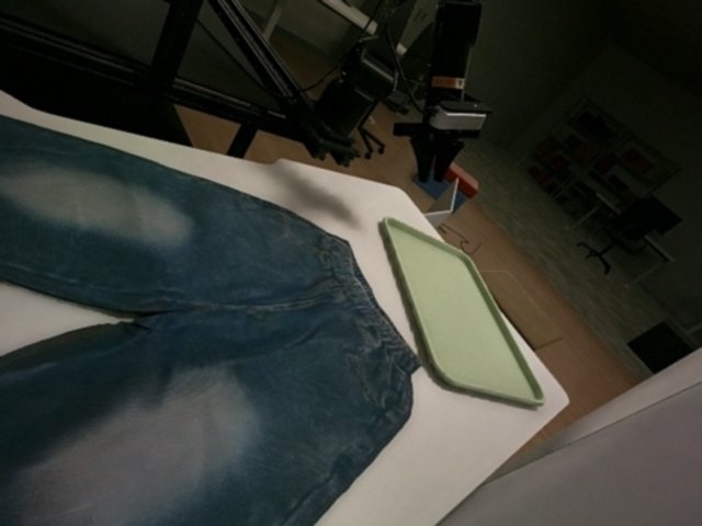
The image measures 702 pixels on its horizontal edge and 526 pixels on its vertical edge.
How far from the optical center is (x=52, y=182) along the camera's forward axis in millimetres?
393

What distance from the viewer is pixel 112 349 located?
316 mm

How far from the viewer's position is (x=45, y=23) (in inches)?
21.93

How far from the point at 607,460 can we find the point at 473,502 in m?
0.17

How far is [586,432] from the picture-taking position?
2.050 ft

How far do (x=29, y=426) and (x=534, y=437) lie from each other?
2081mm

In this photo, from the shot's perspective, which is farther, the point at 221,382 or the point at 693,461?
the point at 221,382

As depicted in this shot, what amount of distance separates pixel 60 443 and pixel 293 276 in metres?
0.29

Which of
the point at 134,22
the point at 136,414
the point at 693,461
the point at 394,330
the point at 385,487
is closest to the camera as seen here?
the point at 693,461

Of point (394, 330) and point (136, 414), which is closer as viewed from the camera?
point (136, 414)

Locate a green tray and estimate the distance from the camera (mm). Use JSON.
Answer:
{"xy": [479, 335], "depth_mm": 700}

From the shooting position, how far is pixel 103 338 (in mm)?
318

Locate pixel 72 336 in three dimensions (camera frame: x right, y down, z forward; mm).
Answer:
(-216, 57, 305)

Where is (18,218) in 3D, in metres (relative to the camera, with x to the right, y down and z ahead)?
(-0.291, -0.039, 0.344)

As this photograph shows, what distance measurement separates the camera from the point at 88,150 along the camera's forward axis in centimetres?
45.3

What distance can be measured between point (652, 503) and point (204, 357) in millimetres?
318

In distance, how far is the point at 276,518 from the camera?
0.30m

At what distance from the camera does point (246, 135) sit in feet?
3.15
